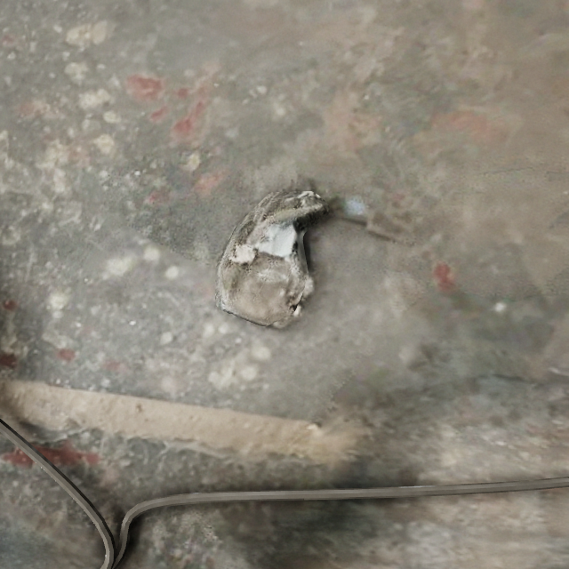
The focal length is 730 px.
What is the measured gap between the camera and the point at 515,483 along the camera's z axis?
0.543m

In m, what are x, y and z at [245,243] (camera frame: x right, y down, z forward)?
(-0.030, -0.032, 0.560)

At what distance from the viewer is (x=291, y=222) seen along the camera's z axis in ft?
1.847

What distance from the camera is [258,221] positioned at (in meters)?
0.564

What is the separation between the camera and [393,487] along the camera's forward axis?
1.769ft

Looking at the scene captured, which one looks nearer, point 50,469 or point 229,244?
point 50,469

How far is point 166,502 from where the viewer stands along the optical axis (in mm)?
525

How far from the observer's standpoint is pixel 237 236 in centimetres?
56.1

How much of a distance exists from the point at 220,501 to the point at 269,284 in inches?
6.44

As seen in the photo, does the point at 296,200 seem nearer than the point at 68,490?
No

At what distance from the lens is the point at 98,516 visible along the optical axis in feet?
1.688

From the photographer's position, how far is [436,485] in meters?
0.542

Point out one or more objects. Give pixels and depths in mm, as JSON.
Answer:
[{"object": "grinder cord", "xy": [112, 552], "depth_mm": 514}, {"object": "dirty grey rag", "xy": [274, 263], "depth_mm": 559}]

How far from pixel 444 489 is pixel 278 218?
0.238 m

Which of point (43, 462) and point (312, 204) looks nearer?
point (43, 462)

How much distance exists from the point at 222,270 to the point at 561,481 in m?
0.299

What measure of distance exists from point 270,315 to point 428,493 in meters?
0.176

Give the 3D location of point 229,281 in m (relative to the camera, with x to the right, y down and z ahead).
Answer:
(-0.041, -0.002, 0.551)
